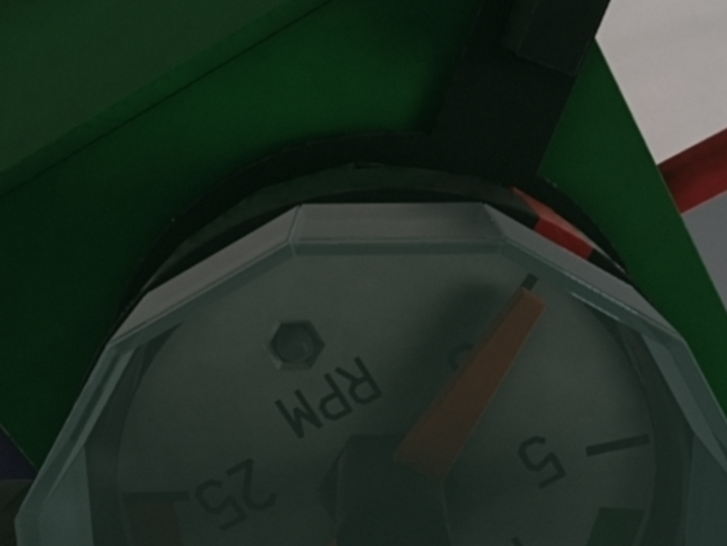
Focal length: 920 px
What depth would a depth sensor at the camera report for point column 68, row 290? 15.1 cm.
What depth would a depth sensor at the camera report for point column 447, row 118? 14.0 cm.
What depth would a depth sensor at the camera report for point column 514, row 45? 12.5 cm.
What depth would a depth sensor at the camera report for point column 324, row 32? 13.8 cm.
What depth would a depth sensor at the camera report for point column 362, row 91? 14.1 cm.
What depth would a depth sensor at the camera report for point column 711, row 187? 16.6 cm.
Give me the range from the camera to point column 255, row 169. 14.2 cm.
